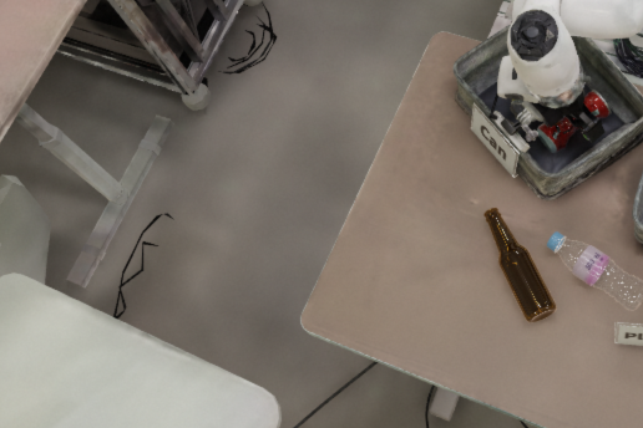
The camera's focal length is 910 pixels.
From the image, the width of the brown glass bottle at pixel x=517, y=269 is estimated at 0.05 meters.
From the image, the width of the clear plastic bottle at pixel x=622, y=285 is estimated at 0.05 meters.
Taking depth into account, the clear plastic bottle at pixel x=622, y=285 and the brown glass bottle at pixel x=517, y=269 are 0.16 meters apart.
